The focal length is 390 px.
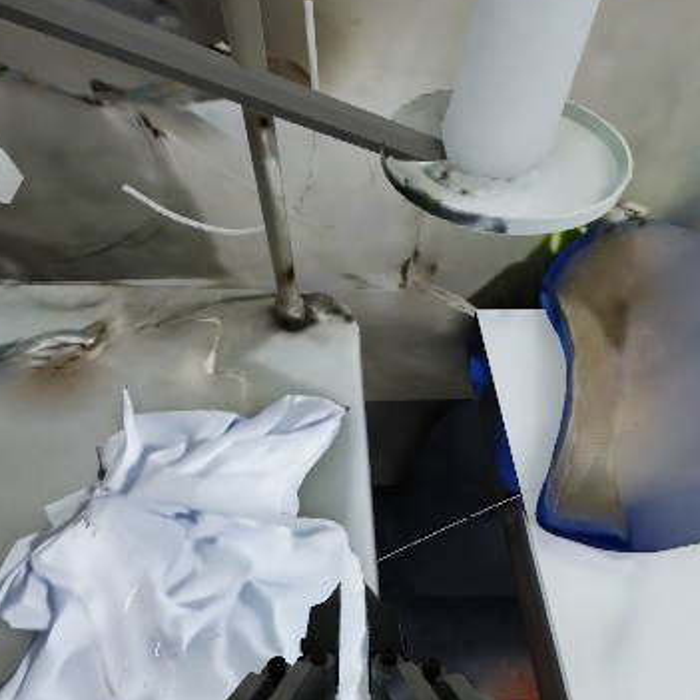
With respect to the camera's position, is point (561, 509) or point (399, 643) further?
point (561, 509)

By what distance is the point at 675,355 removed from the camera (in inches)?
9.34

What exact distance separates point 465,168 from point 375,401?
1.467ft

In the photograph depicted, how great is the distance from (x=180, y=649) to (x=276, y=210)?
247 millimetres

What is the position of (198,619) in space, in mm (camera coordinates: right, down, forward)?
(-79, 142, 175)

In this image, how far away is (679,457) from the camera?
0.215m

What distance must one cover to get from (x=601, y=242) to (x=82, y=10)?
1.109 ft

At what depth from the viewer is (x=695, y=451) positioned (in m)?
0.216

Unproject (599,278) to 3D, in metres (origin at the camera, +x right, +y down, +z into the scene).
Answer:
(0.175, -0.040, 0.291)

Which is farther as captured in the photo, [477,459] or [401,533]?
[401,533]

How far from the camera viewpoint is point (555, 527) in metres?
0.201

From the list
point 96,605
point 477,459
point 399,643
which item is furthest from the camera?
point 477,459

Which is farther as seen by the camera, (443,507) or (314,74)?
(443,507)

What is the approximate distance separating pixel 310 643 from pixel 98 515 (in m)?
0.165

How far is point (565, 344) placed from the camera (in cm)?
28.6

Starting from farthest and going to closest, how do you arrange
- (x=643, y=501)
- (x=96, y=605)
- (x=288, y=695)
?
1. (x=643, y=501)
2. (x=96, y=605)
3. (x=288, y=695)

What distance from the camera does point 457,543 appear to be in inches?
21.15

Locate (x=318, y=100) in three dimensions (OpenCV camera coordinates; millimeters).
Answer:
(-15, -107, 214)

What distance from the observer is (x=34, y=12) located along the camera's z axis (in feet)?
0.598

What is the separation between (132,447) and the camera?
0.235m

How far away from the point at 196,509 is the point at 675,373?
283mm

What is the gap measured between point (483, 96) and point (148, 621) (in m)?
0.302

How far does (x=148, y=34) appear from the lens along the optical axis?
0.632ft
